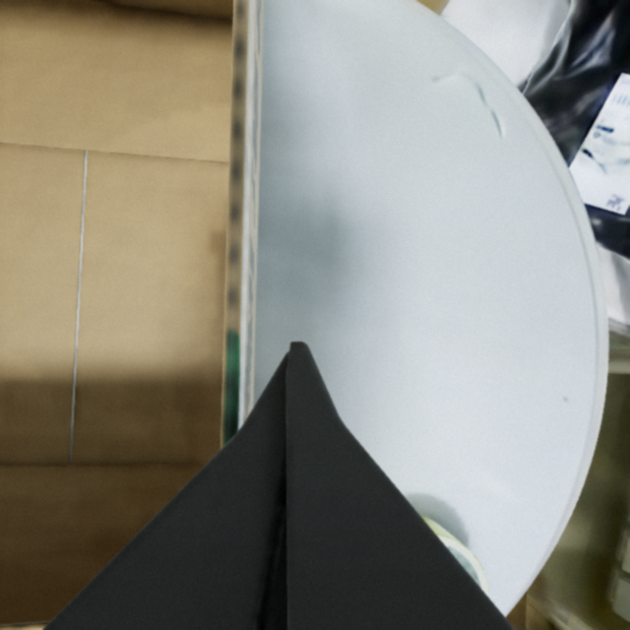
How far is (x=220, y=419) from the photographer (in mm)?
366

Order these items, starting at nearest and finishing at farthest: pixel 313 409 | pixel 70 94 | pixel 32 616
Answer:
pixel 313 409, pixel 32 616, pixel 70 94

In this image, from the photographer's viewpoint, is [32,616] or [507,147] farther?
[507,147]

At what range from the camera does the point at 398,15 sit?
0.413m

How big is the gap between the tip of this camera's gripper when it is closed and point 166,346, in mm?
273

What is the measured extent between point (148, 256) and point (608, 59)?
18.11 inches

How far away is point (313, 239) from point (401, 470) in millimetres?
185

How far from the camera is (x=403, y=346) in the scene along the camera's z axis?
1.290ft

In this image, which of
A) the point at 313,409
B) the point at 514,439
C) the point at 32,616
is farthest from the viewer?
the point at 514,439

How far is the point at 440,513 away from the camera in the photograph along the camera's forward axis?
38.9cm

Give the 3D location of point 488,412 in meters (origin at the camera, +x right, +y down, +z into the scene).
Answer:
(0.136, 0.076, 0.401)

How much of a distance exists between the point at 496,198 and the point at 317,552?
413mm

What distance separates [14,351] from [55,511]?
0.110 meters

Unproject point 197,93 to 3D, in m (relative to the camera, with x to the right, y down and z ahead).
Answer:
(-0.086, -0.163, 0.377)

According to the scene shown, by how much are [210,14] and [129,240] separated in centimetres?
18.0

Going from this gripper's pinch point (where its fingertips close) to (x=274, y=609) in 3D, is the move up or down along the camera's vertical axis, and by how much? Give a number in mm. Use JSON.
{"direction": "down", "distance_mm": 38}

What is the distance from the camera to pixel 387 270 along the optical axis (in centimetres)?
39.6

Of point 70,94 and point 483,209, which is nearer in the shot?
point 70,94

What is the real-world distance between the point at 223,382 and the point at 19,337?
0.314m

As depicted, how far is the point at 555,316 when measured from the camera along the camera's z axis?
41.7 cm

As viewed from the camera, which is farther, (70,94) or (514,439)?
(514,439)

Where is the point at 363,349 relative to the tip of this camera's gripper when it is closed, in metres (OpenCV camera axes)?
(0.040, 0.015, 0.278)

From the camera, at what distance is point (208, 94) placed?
379mm

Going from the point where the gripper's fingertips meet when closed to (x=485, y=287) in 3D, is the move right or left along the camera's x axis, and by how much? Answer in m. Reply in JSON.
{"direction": "right", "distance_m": 0.139}

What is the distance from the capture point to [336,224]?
0.392 m

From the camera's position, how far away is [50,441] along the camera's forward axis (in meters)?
0.347

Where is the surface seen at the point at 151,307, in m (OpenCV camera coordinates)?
(-0.116, -0.005, 0.364)
